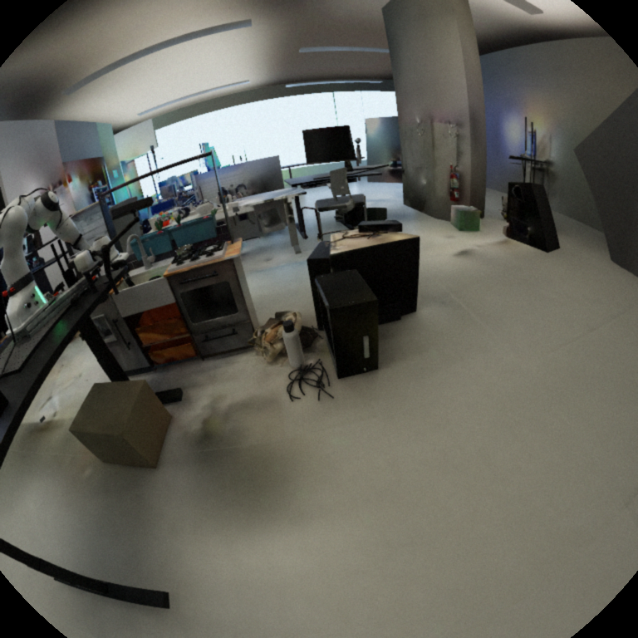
**Question:** How far off is the computer tower at (351, 344) from whoever took this picture (cm)?
**Answer:** 118.7 centimeters.

**Question:** How far off is the carton at (124, 414) from whoever took this picture (cm)?
**Answer:** 88.3 centimeters.

**Question:** How far off is the oven door at (219, 296) from whoever took this picture (cm)?
**Answer:** 136.6 centimeters.

**Question:** How far off is point (179, 457) from whoever took this picture (cm)?
**Answer:** 100.3 centimeters.

**Question:** How far off is the work chair at (336, 177) from whoever took this picture (cm)?
**Answer:** 230.4 centimeters.

**Question:** How far off is point (474, 493) from whoever took this picture (cm)?
**Answer:** 73.0 centimeters.

**Question:** Please tell me the depth of point (109, 414) as seen from the camera. (Unit: cm)
**Answer:** 88.0 centimeters.

